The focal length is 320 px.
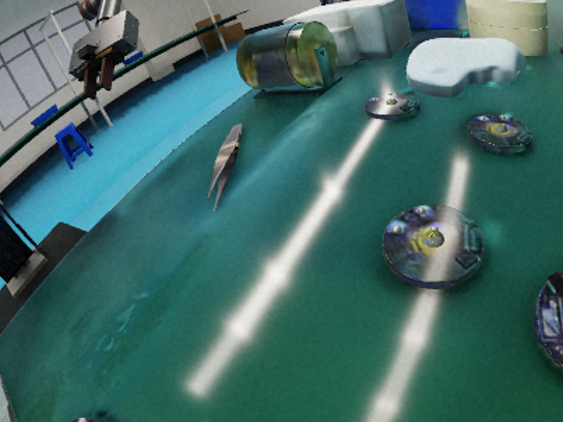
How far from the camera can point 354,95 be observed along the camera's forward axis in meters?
0.248

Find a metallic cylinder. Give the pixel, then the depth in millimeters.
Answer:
(291, 71), 254 millimeters

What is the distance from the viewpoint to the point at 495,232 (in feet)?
0.352

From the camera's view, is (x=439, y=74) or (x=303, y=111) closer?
(x=439, y=74)

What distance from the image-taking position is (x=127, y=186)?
6.502ft

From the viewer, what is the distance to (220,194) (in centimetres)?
18.6

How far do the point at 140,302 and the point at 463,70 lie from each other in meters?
0.273

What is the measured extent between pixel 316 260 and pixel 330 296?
19 millimetres

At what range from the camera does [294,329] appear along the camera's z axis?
0.347 ft

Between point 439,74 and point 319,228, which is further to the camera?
point 439,74

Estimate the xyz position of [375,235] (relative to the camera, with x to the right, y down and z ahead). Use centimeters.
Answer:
(3.9, 1.0, 12.7)

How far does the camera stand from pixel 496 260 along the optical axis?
0.098 meters

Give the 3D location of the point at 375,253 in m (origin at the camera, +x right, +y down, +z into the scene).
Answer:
(0.037, 0.016, 0.120)

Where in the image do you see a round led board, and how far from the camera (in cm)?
(444, 243), 10.7 cm

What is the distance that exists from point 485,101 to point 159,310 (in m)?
0.243

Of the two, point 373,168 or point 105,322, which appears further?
point 373,168

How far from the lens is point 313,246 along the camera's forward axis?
13.3cm

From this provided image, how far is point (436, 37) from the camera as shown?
0.333 metres

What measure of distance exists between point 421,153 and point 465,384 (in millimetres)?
123

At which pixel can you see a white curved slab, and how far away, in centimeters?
(467,60), 21.4 centimeters
